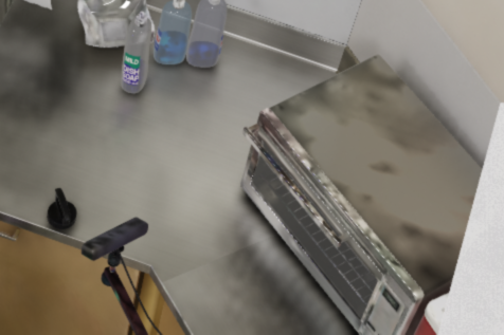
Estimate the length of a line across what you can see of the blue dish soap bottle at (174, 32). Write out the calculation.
Real size: about 8.0 cm
Edge pixels: (157, 30), (189, 34)
Apparent size = sqrt((189 - 157)^2 + (34 - 30)^2) = 32 px
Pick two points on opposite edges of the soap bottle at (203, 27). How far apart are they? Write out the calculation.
Real size: about 7.7 cm
Edge pixels: (192, 25), (223, 31)
Apparent size = sqrt((223 - 192)^2 + (31 - 25)^2) = 32 px
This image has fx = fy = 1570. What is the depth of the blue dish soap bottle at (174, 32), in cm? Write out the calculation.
Distance from the camera = focal length * real size / apparent size = 1570 * 8.0 / 32 = 392.5 cm
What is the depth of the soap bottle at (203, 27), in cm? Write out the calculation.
Distance from the camera = focal length * real size / apparent size = 1570 * 7.7 / 32 = 377.8 cm
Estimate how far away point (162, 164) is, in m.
3.81
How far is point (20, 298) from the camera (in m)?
4.01
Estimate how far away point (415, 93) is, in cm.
376.5
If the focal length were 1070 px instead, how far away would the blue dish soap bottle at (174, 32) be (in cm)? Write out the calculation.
Distance from the camera = focal length * real size / apparent size = 1070 * 8.0 / 32 = 267.5 cm
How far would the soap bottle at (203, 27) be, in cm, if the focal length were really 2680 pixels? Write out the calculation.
Distance from the camera = focal length * real size / apparent size = 2680 * 7.7 / 32 = 644.9 cm
